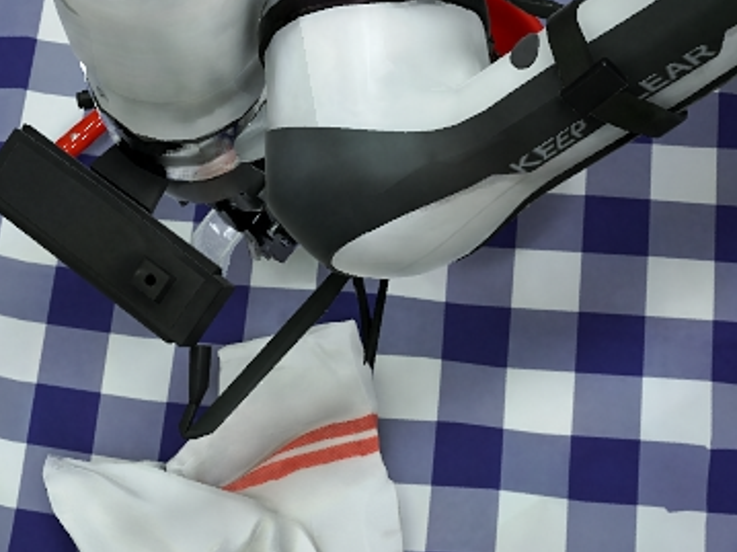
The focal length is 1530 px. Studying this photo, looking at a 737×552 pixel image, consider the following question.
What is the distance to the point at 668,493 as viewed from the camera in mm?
974

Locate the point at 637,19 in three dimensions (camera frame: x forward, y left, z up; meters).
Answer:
(0.516, -0.090, 0.086)

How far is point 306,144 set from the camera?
0.585 meters

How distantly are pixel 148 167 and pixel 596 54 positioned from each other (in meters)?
0.267

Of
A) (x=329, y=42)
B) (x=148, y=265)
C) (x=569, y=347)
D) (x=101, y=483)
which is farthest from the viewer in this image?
(x=569, y=347)

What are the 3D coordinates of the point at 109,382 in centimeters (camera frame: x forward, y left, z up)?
(99.7, 16.9, -7.0)

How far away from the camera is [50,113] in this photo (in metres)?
1.052

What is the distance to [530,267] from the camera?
1.017m

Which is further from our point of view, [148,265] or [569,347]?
[569,347]

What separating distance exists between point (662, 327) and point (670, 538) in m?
0.136

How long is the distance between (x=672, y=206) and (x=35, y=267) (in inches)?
16.81

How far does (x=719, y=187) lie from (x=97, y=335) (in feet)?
1.394

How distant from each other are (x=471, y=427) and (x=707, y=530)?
0.158 metres

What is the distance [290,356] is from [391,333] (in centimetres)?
7.1

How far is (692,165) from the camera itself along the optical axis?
1037 millimetres

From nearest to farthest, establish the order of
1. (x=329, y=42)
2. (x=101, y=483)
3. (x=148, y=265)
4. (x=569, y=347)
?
(x=329, y=42)
(x=148, y=265)
(x=101, y=483)
(x=569, y=347)

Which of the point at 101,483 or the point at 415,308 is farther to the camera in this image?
the point at 415,308

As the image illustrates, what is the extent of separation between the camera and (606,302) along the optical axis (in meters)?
1.010

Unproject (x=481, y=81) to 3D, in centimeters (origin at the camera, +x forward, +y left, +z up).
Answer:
(55.7, -4.1, 7.1)

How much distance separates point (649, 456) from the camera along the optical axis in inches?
38.61

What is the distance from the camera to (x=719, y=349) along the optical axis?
1000mm

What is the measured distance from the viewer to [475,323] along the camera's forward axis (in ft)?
3.303

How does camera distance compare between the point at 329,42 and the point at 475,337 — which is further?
the point at 475,337
